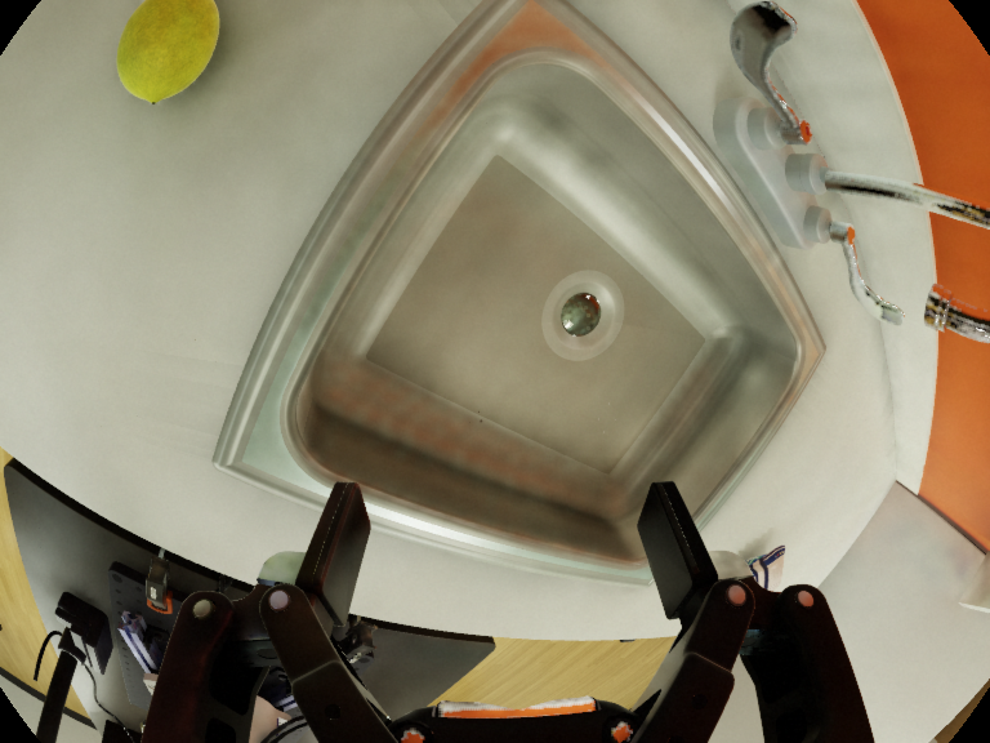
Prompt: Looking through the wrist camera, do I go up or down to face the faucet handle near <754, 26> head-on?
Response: Shift up.

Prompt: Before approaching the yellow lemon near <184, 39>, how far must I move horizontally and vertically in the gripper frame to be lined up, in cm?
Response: In the gripper's frame, pointing the fingers straight at the yellow lemon near <184, 39> calls for a shift of 13.8 cm left and 17.1 cm up.

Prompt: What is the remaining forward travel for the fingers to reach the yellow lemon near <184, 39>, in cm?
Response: Roughly 5.8 cm.

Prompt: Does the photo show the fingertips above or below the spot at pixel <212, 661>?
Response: In the photo, the fingertips are above the spot at pixel <212, 661>.

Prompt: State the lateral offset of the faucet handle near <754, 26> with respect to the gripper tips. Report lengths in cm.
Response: 12.3 cm right to line up with the faucet handle near <754, 26>.

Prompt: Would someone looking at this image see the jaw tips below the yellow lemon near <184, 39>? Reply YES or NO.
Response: YES.

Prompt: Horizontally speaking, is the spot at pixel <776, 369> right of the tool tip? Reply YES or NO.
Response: YES

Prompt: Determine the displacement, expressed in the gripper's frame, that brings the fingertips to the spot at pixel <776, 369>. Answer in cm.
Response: The hand-frame displacement from the fingertips to the spot at pixel <776, 369> is 31.9 cm right, 9.1 cm down and 24.5 cm forward.

